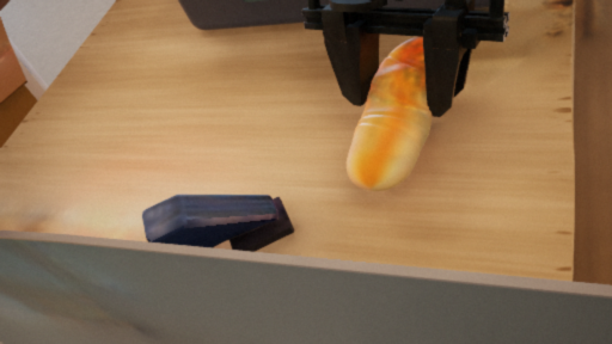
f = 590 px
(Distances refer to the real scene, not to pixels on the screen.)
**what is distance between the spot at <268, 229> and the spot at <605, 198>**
16.2 cm

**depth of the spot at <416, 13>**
26.9 cm

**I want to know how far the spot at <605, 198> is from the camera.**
27.5 cm

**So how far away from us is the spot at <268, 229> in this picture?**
29.8 cm

